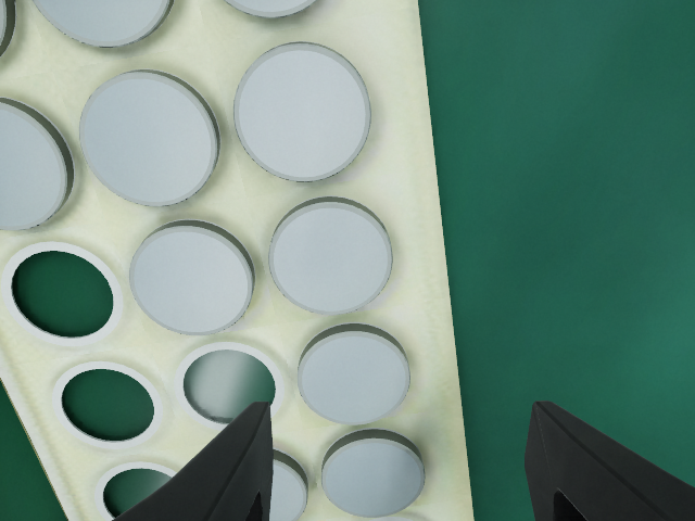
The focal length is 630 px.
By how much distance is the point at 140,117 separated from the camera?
0.397 feet

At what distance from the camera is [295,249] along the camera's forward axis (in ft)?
0.438

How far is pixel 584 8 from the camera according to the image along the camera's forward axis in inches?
4.72

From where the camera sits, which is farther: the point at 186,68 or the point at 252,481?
the point at 186,68

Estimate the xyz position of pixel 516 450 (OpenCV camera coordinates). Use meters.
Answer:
(0.045, 0.051, 0.166)

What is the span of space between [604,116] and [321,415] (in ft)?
0.304

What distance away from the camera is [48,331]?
149mm

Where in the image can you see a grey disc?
(353, 358)

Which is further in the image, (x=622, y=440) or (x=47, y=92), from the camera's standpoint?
(x=622, y=440)

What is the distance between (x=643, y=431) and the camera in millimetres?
164

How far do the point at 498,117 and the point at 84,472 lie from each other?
136 mm

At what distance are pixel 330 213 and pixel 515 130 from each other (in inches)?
1.65

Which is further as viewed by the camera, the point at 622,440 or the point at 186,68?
the point at 622,440

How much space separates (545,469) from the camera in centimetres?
9.8

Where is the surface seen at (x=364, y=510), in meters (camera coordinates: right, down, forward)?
(0.004, 0.066, 0.166)

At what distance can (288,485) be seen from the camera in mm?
161

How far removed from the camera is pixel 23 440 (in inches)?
6.39

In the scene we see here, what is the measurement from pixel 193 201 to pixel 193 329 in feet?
0.096
